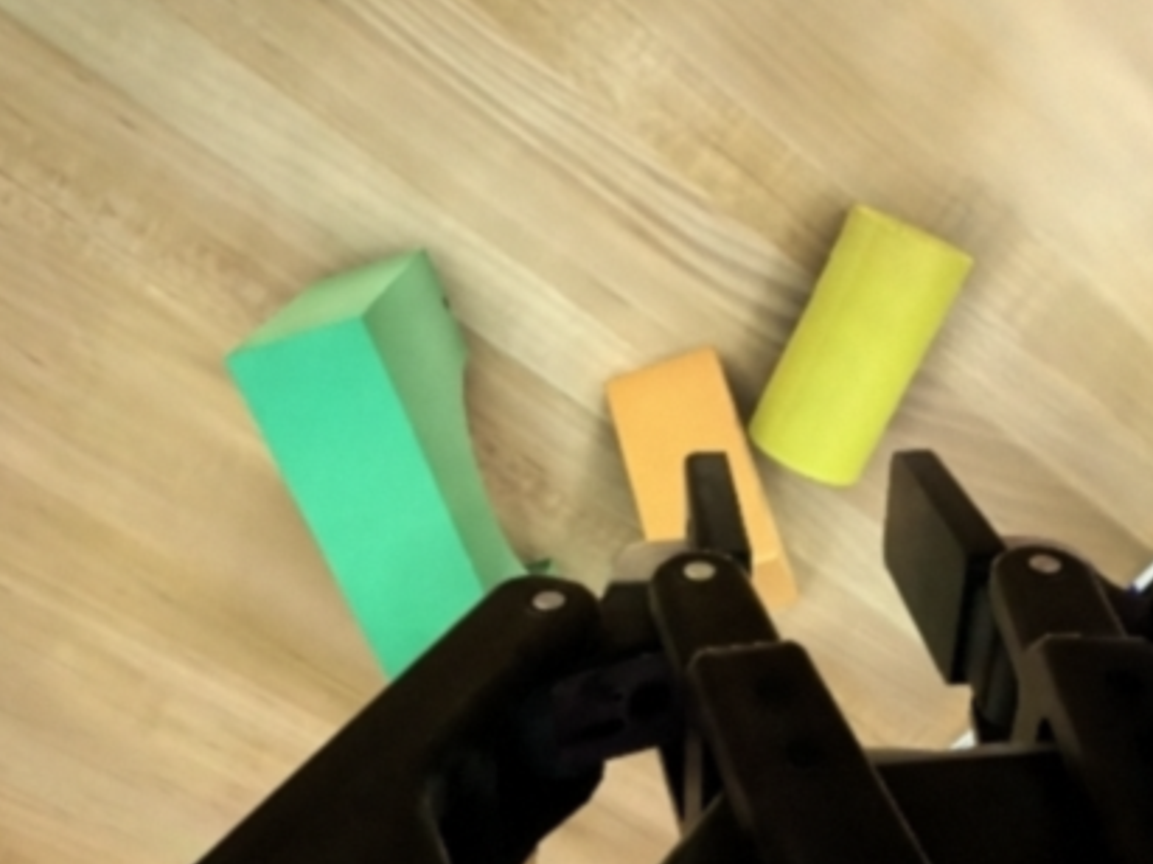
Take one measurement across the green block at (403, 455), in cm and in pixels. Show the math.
Real span ≈ 5.4 cm
Opposite edges: (300, 508), (465, 425)
Span in pixels = √((465 − 300)² + (508 − 425)²) = 185 px
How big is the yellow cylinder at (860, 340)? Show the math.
Real span ≈ 7.8 cm
Opposite edges: (795, 470), (917, 227)
Span in pixels = √((917 − 795)² + (470 − 227)²) = 272 px
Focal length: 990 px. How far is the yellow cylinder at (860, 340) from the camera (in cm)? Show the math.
Distance = focal length × real span / span in pixels = 990 × 7.8 / 272 = 28.4 cm
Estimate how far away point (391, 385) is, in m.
0.243
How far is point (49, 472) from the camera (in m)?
0.331
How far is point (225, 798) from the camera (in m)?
0.394
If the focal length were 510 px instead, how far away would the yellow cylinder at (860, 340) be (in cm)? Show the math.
Distance = focal length × real span / span in pixels = 510 × 7.8 / 272 = 14.6 cm
